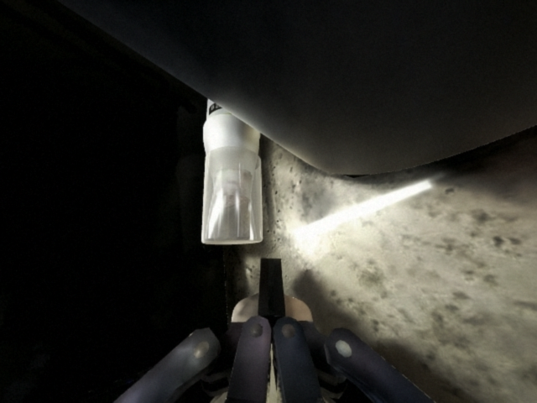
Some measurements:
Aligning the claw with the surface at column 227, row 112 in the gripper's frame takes 3.7cm to the left and 9.3cm up.
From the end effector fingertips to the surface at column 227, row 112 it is 13.2cm.
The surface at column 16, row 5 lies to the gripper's left.
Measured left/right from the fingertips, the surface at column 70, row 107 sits 14.0cm to the left.
